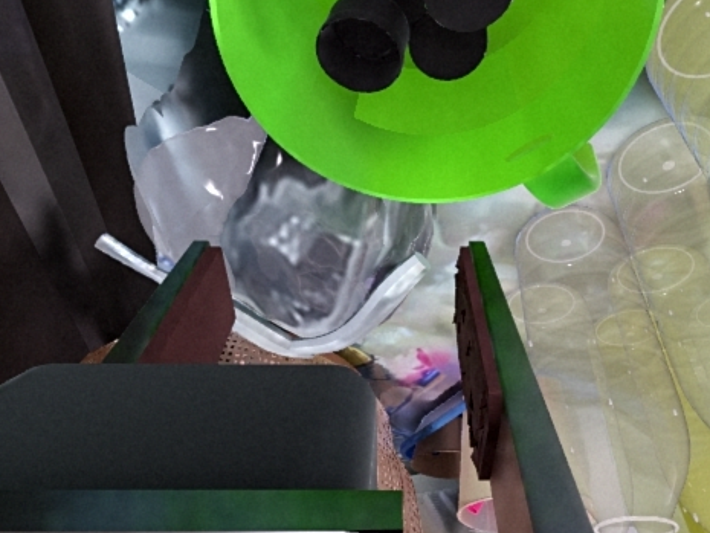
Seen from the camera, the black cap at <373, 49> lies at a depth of twenty centimetres.
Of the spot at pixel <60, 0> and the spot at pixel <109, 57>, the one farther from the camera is the spot at pixel <109, 57>.
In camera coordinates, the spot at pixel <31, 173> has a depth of fifty-two centimetres.
